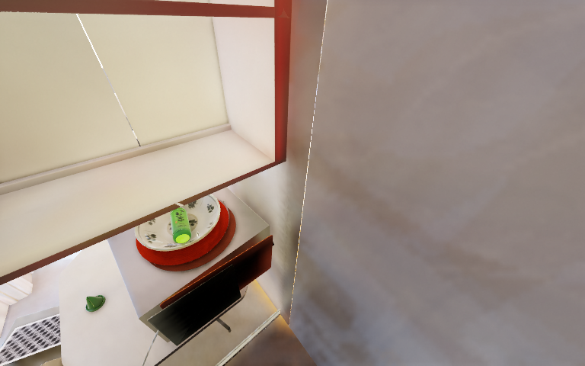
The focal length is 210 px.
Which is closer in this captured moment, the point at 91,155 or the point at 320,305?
the point at 91,155

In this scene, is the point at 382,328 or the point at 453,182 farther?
the point at 382,328

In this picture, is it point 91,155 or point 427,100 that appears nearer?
point 427,100

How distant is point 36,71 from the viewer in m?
0.459

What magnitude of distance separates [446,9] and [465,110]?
0.428ft

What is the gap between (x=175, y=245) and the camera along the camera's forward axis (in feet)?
2.751

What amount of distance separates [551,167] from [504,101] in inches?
3.77

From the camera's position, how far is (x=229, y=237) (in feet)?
2.971

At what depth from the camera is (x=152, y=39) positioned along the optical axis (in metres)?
0.558

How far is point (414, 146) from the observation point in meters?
0.364

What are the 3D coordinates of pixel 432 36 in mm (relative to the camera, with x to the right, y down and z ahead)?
(193, -202, 290)

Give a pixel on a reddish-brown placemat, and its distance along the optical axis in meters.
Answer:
(189, 266), 0.798 meters

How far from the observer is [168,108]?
0.666m

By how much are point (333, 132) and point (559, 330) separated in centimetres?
48.7

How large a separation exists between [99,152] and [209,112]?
34.5 centimetres

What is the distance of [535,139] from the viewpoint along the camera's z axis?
10.00 inches

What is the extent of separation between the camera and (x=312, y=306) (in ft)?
3.377

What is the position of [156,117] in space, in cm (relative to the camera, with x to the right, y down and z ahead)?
(-42.7, -20.4, 65.6)
